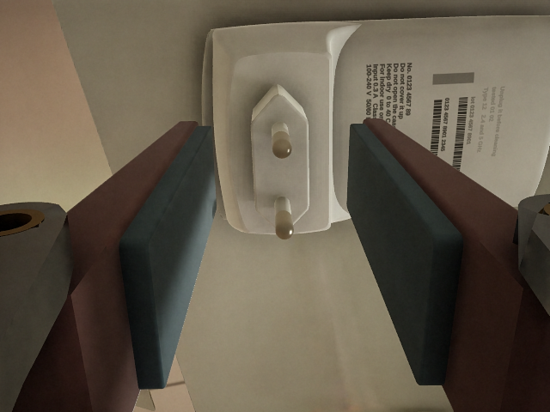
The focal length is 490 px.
[request] Which object has the greater depth, the surface at 353,134 or the surface at 8,390?
[reply] the surface at 353,134
[request] Distance of the surface at 478,132 from the lens? A rough figure will do.
[reply] about 6 in
[request] Depth estimate for the surface at 427,322, please. A rough figure will do.
[reply] about 2 in
[request] From this vantage point, how far off is the surface at 210,188? A rough figure will do.
[reply] about 4 in
[request] What depth does the camera see the surface at 283,221 at? A rough figure will do.
[reply] about 4 in
[request] How far from the camera would you say the surface at 307,183 is? A rough figure will do.
[reply] about 5 in
[request] Estimate, in the real 3D scene, the distance from the surface at 307,183 to the surface at 210,188. A rough figure will do.
[reply] about 1 in
